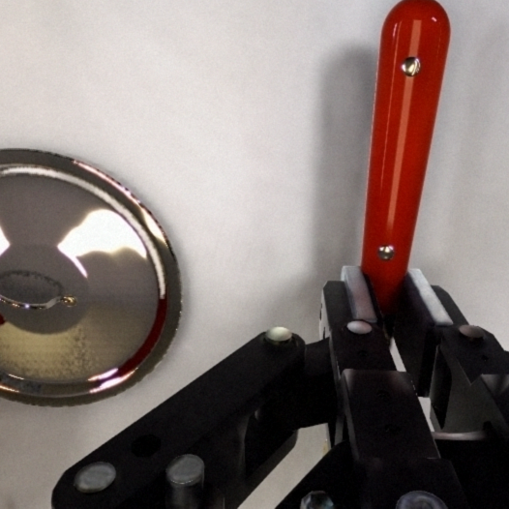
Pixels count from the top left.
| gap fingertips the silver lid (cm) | 11.1 |
